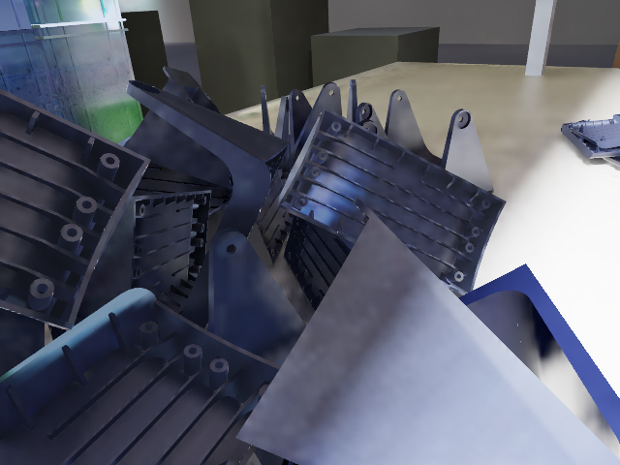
I'm trying to figure out if the bracket near (250, 192) or point (190, 84) is closer to the camera. Which? Reply in plain English. -> Of the bracket near (250, 192) and point (190, 84), the one in front from the camera's view is the bracket near (250, 192).
How far back from the lens is point (583, 364)? Reply in plain English. -> Point (583, 364) sits 18.9 cm from the camera.
Is it point (591, 319) or point (327, 415) that's closer to the camera? Reply in plain English. -> When point (591, 319) and point (327, 415) are compared by distance to the camera, the closer is point (327, 415).
Compare the depth of point (158, 235) and point (462, 67); which is closer to the camera? Reply in plain English. -> Between point (462, 67) and point (158, 235), the nearer to the camera turns out to be point (158, 235).
So how far away from us is point (545, 267) in this picture? Reply in plain English. -> Measured from the camera, point (545, 267) is 37.5 cm away.
